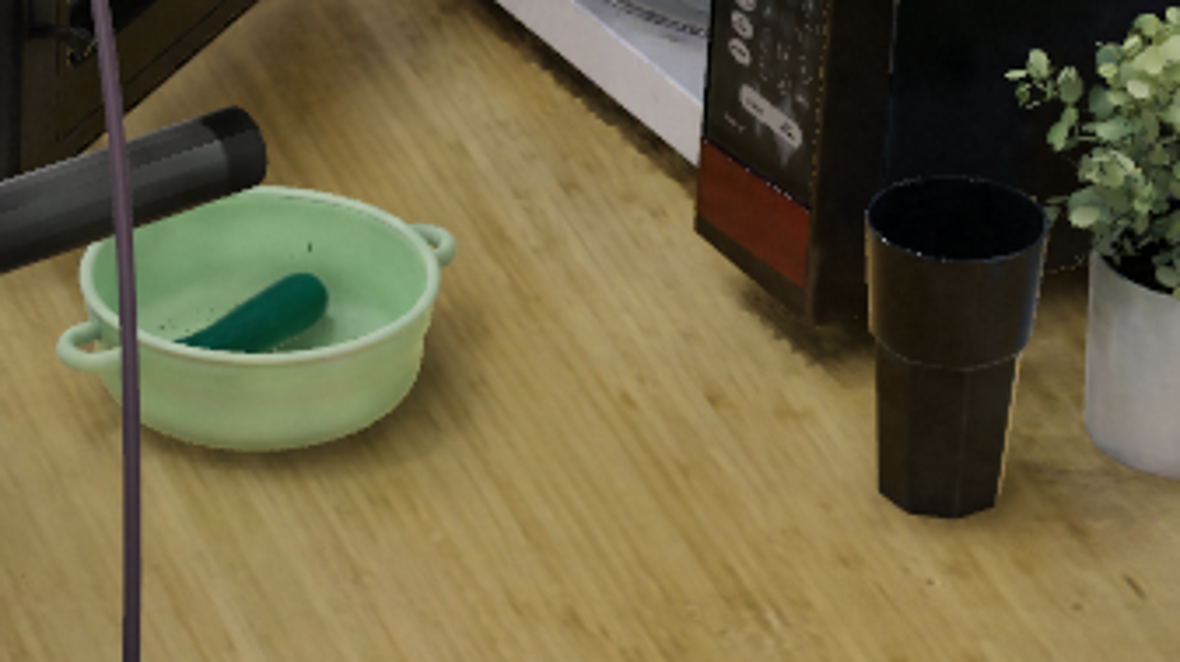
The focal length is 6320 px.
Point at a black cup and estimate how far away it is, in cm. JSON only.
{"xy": [957, 425], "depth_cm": 265.9}
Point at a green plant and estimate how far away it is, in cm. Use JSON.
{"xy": [1178, 292], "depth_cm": 267.5}
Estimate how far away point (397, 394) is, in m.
2.725
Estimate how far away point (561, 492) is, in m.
2.689
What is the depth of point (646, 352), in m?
2.803
